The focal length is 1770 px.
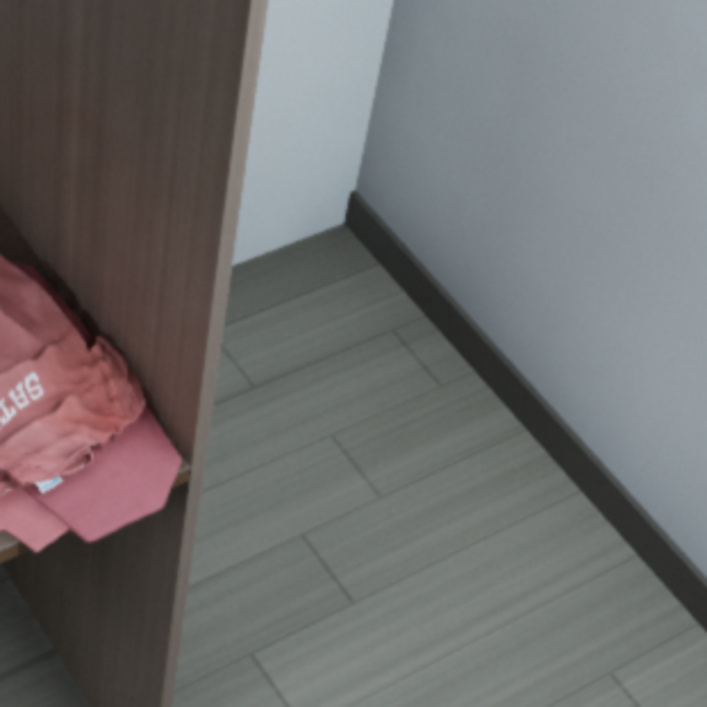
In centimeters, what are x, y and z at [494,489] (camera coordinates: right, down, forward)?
(22.4, 21.8, 286.8)

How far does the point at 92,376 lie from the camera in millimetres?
1872

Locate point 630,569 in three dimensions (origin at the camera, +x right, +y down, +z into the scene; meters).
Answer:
(0.430, 0.336, 2.805)

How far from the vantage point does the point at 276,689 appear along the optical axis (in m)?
2.57

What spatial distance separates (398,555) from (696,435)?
490mm

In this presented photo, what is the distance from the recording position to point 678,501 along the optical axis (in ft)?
8.88

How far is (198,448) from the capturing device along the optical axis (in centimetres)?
184.9

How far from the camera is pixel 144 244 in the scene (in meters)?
1.76

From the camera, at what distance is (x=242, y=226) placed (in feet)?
9.99

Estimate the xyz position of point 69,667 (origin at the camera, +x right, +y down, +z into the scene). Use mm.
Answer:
(-407, 448, 2520)

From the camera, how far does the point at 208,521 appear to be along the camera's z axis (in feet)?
9.00

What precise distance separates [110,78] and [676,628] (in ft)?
4.75

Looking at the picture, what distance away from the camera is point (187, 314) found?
1735mm

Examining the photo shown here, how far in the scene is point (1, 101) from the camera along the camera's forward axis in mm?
1958
